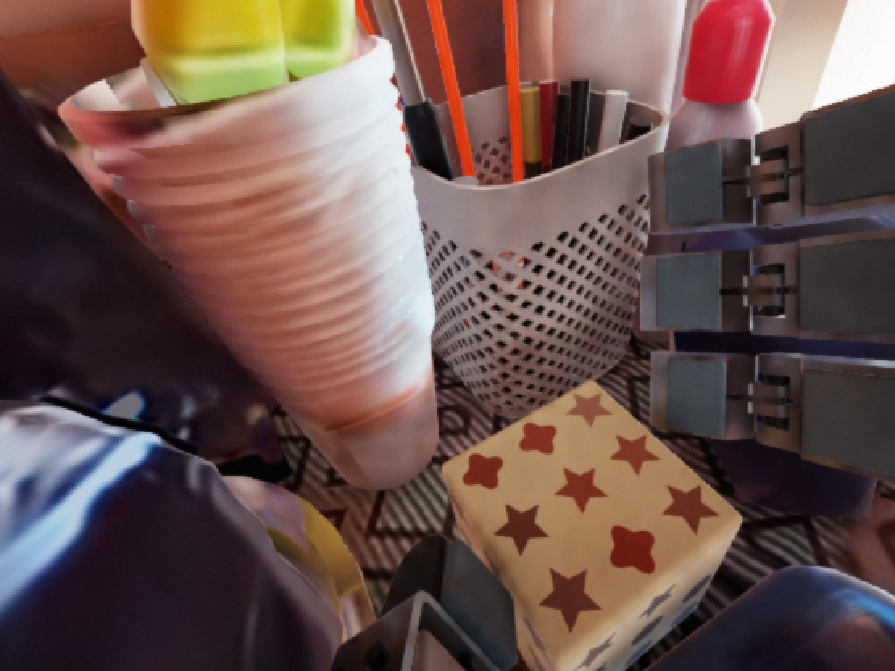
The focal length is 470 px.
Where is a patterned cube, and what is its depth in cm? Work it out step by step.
Position in the image: (534, 505)
Edges: (532, 412), (661, 638)
Apparent size = sqrt((661 - 532)^2 + (638 - 412)^2) = 260 px
True size: about 7.2 cm
Distance = focal length * true size / apparent size = 470 * 7.2 / 260 = 13.0 cm
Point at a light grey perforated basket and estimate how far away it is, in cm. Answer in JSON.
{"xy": [500, 228], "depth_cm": 14.5}
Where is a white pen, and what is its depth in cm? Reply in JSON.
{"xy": [615, 128], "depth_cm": 18.3}
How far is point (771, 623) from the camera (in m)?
0.113
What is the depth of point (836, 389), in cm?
11.5
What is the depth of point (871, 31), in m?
0.362
